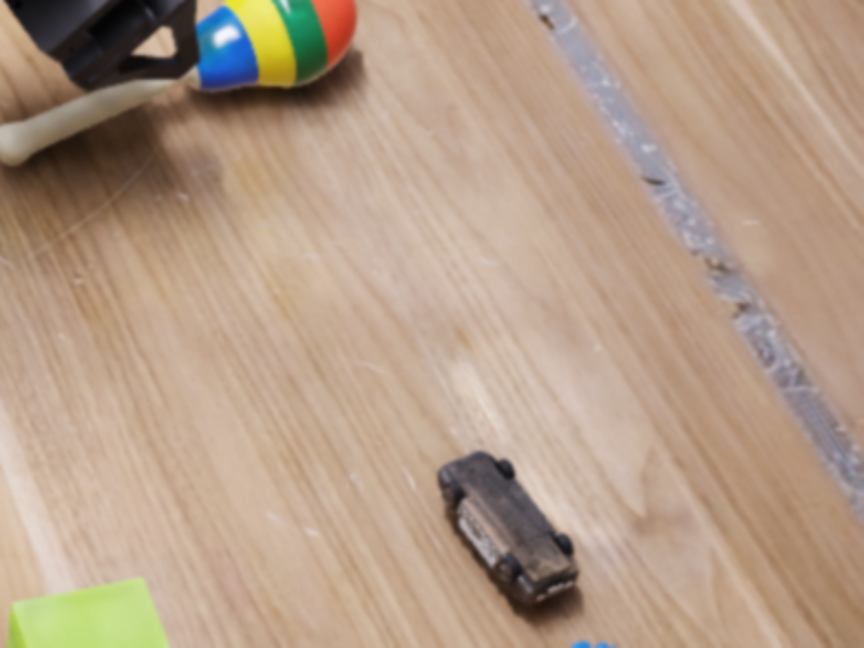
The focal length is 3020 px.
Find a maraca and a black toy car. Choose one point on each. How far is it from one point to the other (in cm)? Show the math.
Maraca: at (272, 40), depth ≈ 142.5 cm
Black toy car: at (535, 573), depth ≈ 125.0 cm
Gap in the image plane ≈ 24.7 cm
Depth gap = 142.5 - 125.0 = 17.5 cm
Distance = sqrt(gap in the image plane^2 + depth gap^2) = sqrt(24.7^2 + 17.5^2) = 30.3 cm
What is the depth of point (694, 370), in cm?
136.6
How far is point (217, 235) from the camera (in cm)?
139.6
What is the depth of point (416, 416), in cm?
133.3
